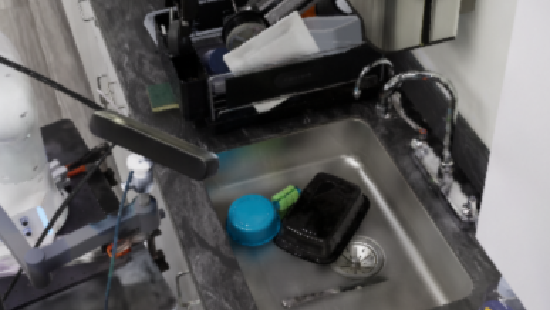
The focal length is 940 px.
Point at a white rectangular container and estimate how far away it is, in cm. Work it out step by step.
Position in the image: (276, 43)
Edges: (237, 70), (308, 30)
Size in the image = √((308 − 237)² + (70 − 30)²) = 81 px
True size ≈ 17.2 cm
Depth = focal length × true size / size in the image = 940 × 17.2 / 81 = 199.6 cm
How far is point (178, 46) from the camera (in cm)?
201.2
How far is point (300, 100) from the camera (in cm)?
211.3
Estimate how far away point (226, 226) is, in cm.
203.7
